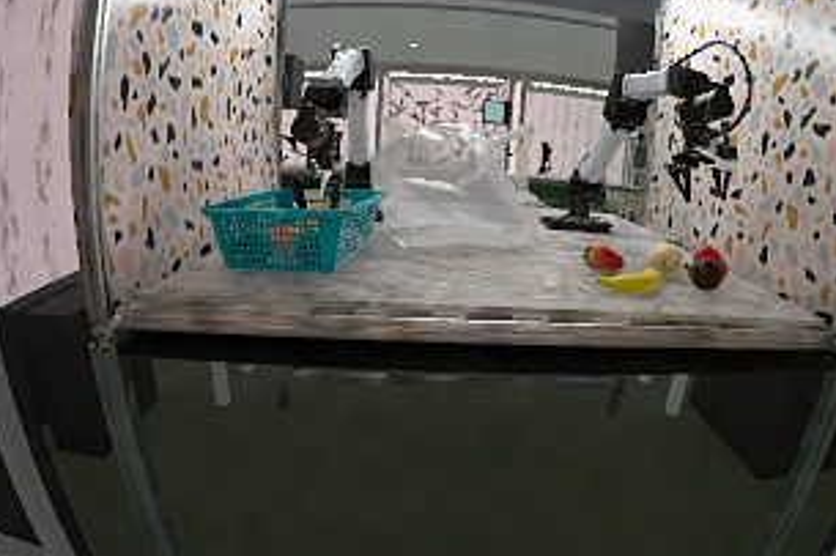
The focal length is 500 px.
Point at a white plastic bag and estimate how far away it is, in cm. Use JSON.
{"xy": [426, 184], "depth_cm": 100.1}
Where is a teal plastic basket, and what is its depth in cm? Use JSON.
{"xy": [335, 256], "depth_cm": 75.6}
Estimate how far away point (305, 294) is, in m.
0.662
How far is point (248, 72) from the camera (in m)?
1.183
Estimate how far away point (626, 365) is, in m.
0.684
